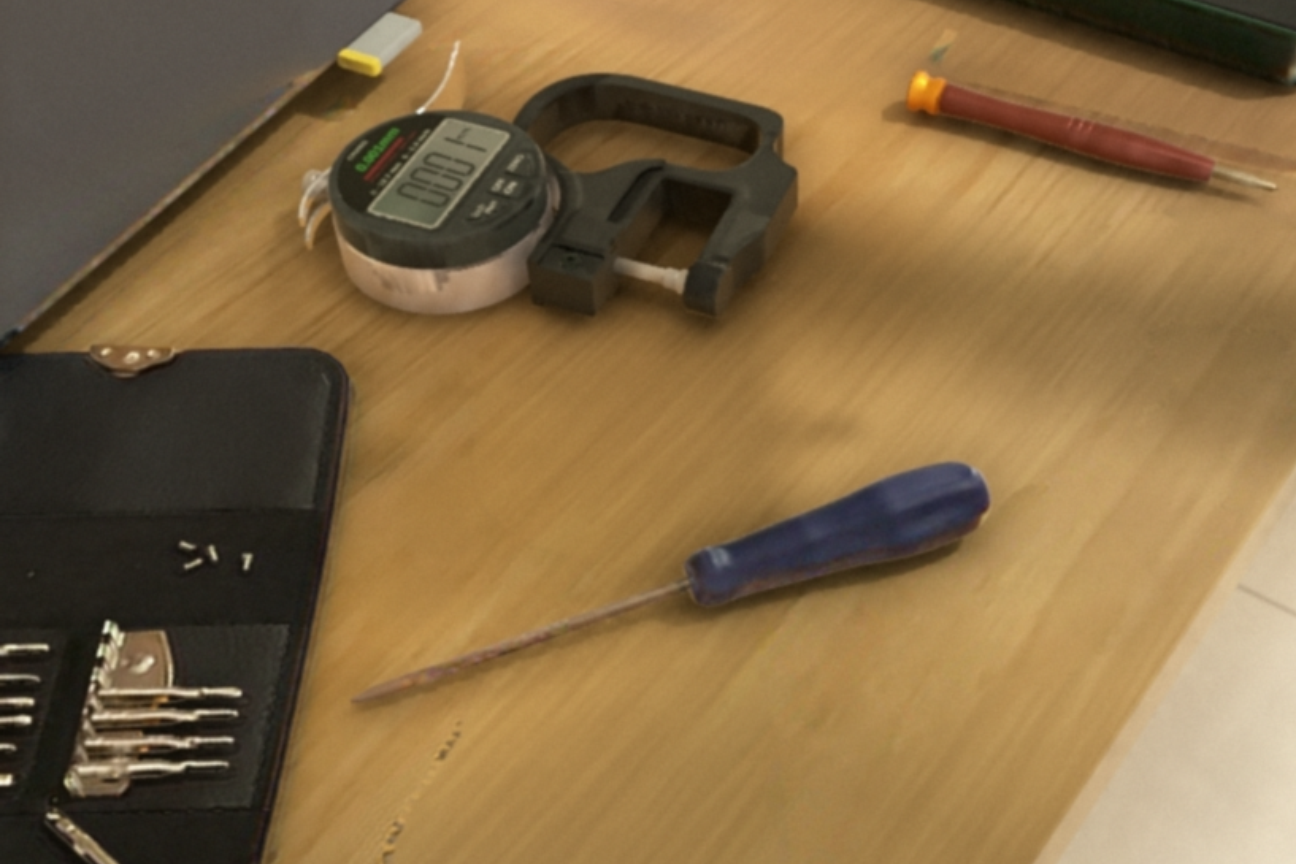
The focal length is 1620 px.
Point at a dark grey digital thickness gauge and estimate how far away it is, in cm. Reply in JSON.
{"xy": [419, 186], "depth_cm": 41.2}
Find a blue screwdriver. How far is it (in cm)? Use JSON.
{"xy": [843, 539], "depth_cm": 35.3}
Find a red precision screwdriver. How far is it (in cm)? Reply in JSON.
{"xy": [927, 91], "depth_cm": 47.3}
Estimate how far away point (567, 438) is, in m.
0.39
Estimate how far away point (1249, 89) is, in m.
0.49
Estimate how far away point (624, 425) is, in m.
0.39
